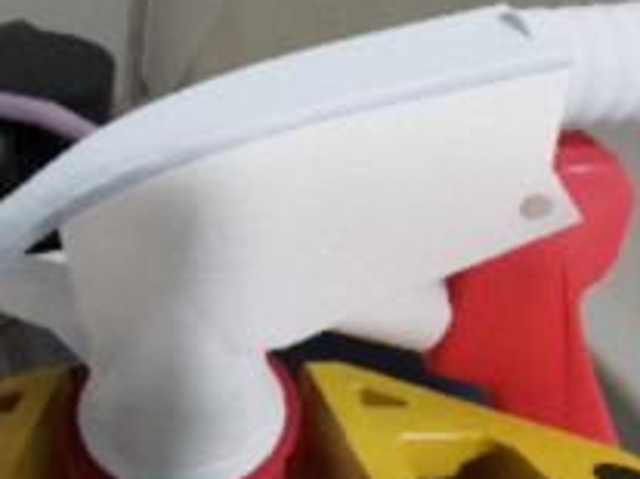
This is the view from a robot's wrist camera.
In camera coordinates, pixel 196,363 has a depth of 0.07 m.
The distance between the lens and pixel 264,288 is 0.07 m.
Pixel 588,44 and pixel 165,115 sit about 0.04 m from each other.
